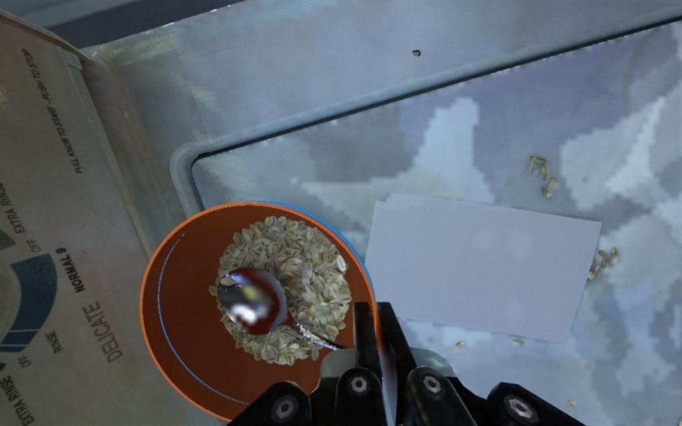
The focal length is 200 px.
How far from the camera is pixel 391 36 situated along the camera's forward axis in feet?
0.458

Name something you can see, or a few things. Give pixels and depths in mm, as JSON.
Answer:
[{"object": "white sheet", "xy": [543, 293], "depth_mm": 154}, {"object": "metal spoon", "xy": [268, 305], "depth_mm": 133}, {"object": "rolled oats", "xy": [293, 228], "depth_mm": 133}]

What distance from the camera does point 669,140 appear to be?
0.482 ft

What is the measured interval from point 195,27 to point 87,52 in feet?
0.237

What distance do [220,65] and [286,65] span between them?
0.046 metres

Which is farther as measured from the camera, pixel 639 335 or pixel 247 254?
pixel 639 335

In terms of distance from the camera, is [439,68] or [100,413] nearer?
[100,413]

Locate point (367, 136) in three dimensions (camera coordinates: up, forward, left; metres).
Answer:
(0.056, 0.147, -0.020)

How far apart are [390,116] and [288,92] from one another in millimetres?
76

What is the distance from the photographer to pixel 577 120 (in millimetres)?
145

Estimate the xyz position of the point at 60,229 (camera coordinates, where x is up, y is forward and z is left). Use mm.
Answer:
(-8, 100, 140)

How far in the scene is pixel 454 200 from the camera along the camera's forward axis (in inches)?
5.87

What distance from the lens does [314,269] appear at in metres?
0.133

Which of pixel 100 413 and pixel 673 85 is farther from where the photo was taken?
pixel 673 85

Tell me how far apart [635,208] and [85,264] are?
360 mm

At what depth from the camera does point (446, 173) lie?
14.8 centimetres

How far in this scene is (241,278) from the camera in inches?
5.40

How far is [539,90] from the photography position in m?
0.144
